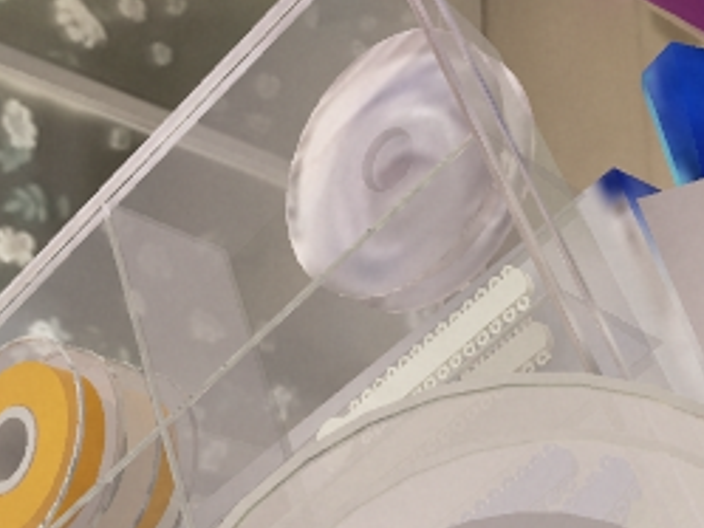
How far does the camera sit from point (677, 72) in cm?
41.2

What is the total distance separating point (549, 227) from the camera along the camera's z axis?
0.747ft

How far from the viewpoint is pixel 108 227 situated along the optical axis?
310 millimetres

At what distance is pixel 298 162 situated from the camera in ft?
1.01

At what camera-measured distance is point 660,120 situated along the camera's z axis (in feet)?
1.34
